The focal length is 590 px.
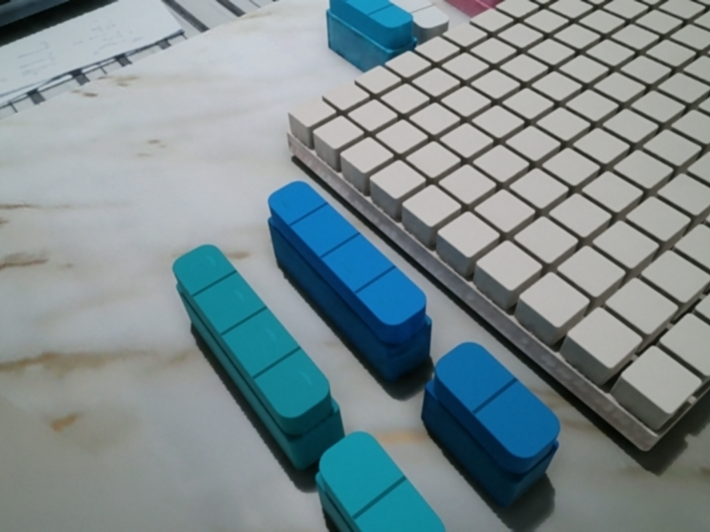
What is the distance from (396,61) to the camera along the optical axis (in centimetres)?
47.6

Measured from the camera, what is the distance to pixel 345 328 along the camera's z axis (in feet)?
1.178

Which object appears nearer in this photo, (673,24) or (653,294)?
(653,294)

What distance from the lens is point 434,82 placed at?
0.457 m

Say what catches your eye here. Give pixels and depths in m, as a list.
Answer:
- long blue building block (349, 272): 0.325 m
- long teal building block (235, 330): 0.305 m

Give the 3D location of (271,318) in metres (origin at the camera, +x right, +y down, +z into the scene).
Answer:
(-0.044, 0.027, 0.309)

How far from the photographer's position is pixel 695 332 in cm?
30.7

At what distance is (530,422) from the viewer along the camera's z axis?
26.8 centimetres

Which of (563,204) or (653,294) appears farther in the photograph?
(563,204)

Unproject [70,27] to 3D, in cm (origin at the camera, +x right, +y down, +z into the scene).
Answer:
(-30.6, -25.6, 62.4)

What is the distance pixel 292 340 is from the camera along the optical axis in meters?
0.300

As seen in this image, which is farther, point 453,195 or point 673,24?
point 673,24

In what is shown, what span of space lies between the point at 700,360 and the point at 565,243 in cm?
9.3

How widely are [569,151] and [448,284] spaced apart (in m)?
0.126

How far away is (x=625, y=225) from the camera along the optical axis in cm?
35.8

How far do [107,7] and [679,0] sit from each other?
22.46 inches

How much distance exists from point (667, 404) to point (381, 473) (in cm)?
13.9

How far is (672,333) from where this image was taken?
307 millimetres
